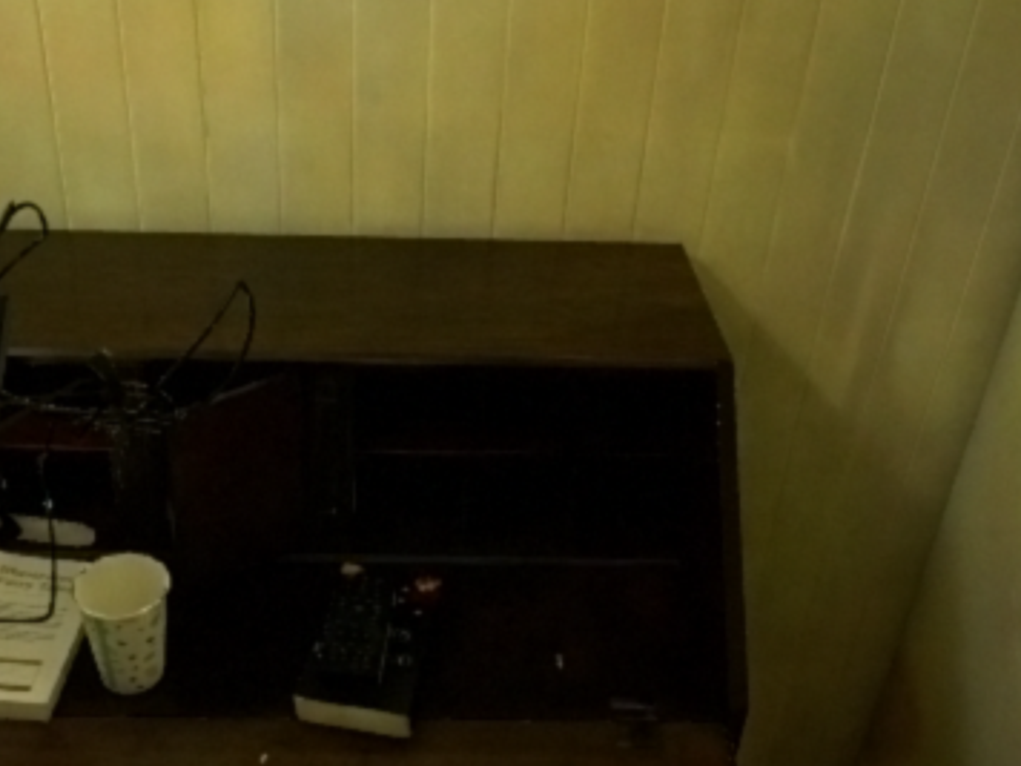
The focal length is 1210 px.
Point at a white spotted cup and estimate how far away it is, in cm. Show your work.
Location: (130, 652)
Edges: (120, 553), (120, 690)
Size in the image = 690 - 553 = 137 px
Real size ≈ 12.8 cm
Depth = focal length * real size / size in the image = 1210 * 12.8 / 137 = 113.1 cm
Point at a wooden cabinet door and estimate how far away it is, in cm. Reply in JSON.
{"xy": [250, 443], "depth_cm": 120.8}
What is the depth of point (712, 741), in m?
1.124
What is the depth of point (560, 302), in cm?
128.6
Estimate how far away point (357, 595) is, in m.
1.190
